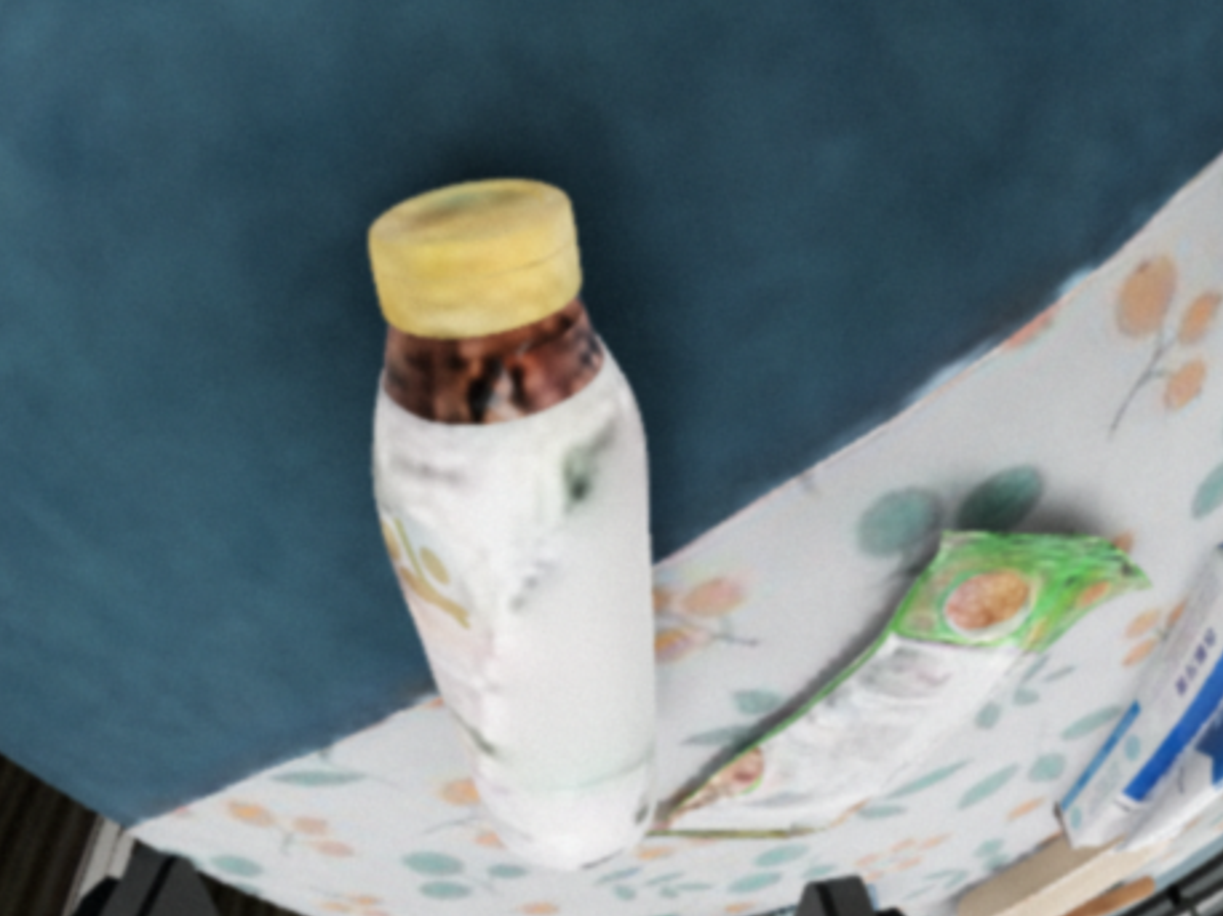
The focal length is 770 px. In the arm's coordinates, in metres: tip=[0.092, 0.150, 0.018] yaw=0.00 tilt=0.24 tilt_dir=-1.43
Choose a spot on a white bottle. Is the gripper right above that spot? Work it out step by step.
White bottle: pixel (532, 431)
Spot straight below the gripper: (503, 588)
Offset right in the picture ≈ 0.007 m
Offset up in the picture ≈ 0.033 m
Picture right, in the arm's axes = (cos(yaw), sin(yaw)) = (cos(0.00), sin(0.00)) = (1.000, 0.000)
Picture up, in the arm's axes = (-sin(yaw), cos(yaw)) = (0.000, 1.000)
Move = offset right × picture right + offset up × picture up = 0.007 × (1.000, 0.000) + 0.033 × (0.000, 1.000) = (0.007, 0.033) m
Target = tip + move = (0.092, 0.150) + (0.007, 0.033) = (0.099, 0.183) m
Distance to move = √(0.007² + 0.033²) = 0.034 m
Lined up (within 0.02 m)? 0.034 ≥ 0.02, so no
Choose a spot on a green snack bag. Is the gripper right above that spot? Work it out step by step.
Green snack bag: pixel (786, 773)
Spot straight below the gripper: (503, 588)
Offset right in the picture ≈ 0.101 m
Offset up in the picture ≈ -0.159 m
Picture right, in the arm's axes = (cos(yaw), sin(yaw)) = (cos(0.00), sin(0.00)) = (1.000, 0.000)
Picture up, in the arm's axes = (-sin(yaw), cos(yaw)) = (0.000, 1.000)
Move = offset right × picture right + offset up × picture up = 0.101 × (1.000, 0.000) + (-0.159) × (0.000, 1.000) = (0.101, -0.159) m
Target = tip + move = (0.092, 0.150) + (0.101, -0.159) = (0.193, -0.009) m
Distance to move = √(0.101² + (-0.159)²) = 0.188 m
Lined up (within 0.02 m)? 0.188 ≥ 0.02, so no
